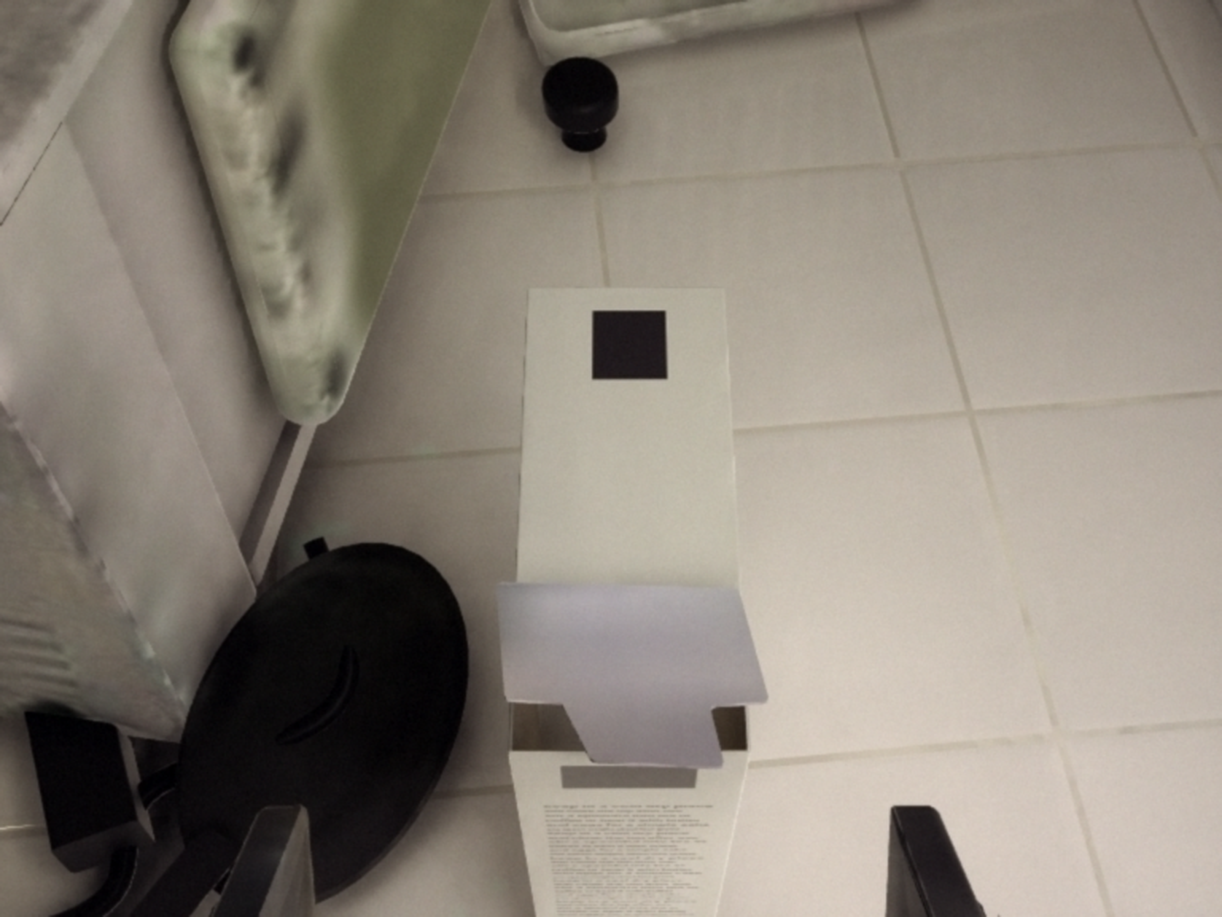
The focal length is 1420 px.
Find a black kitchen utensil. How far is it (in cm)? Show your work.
Position in the image: (236, 774)
Opposite edges: (189, 709), (438, 781)
Span in pixels = √((438 - 189)² + (781 - 709)²) = 259 px
Actual span ≈ 6.8 cm
Depth = focal length × actual span / span in pixels = 1420 × 6.8 / 259 = 37.3 cm
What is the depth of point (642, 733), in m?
0.20
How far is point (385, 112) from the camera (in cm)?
39.8
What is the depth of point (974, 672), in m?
0.41
